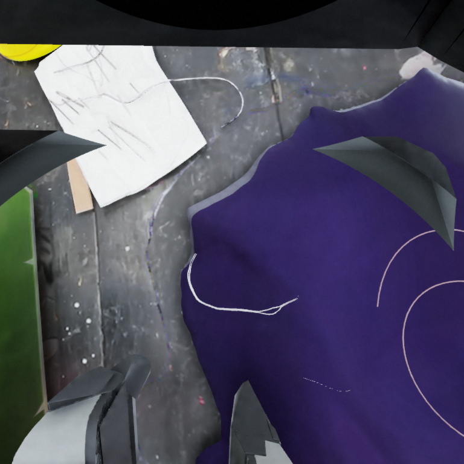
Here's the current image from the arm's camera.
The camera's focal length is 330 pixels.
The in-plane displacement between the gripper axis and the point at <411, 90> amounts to 9.9 centimetres right and 11.8 centimetres up.
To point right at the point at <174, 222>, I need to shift 1.0 centimetres left and 5.5 centimetres up.
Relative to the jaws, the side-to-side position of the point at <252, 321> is 2.7 centimetres right.
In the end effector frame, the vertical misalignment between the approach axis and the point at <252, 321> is 2.0 centimetres up.
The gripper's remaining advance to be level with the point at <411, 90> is 5.8 centimetres.
